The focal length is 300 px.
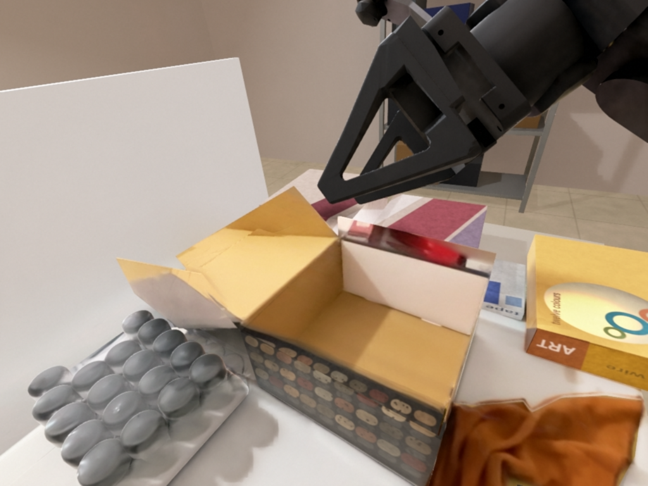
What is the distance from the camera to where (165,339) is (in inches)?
16.93

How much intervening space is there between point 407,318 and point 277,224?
28.1cm

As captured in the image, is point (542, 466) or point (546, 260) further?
point (546, 260)

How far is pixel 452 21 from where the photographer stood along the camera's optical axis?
13.9cm

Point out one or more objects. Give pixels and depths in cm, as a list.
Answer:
- open cardboard box (307, 300): 51.2 cm

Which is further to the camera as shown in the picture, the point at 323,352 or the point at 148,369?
the point at 323,352

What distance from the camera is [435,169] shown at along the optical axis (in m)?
0.141

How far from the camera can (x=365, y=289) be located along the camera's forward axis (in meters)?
0.583

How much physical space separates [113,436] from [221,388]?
4.81 inches

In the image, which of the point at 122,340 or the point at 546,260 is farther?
the point at 546,260

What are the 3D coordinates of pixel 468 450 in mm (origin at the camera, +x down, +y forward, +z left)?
(231, 335, -161)

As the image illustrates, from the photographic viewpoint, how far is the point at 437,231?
0.605m

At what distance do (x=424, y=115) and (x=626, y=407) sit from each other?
19.53 inches

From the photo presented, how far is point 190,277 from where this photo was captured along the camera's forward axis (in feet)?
1.257

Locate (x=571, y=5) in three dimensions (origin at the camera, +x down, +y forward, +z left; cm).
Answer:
(-11.2, 14.2, -11.7)

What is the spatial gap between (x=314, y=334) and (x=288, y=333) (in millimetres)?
55

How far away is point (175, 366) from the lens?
396mm

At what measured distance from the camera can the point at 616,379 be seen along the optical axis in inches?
16.23
